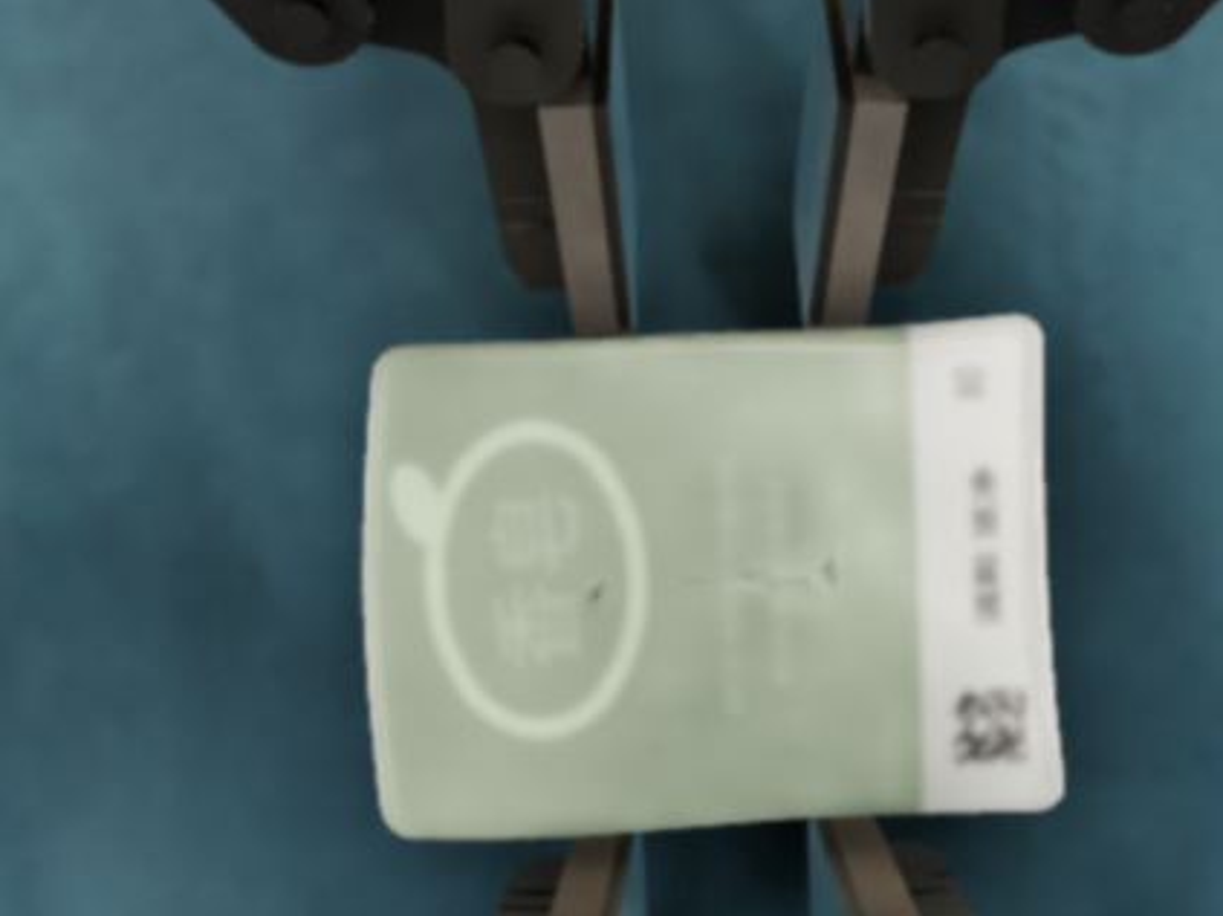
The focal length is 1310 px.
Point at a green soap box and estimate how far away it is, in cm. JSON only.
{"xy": [761, 573], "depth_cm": 13.2}
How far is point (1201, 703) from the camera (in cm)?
16.2
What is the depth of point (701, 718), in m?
0.131
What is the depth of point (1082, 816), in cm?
15.9
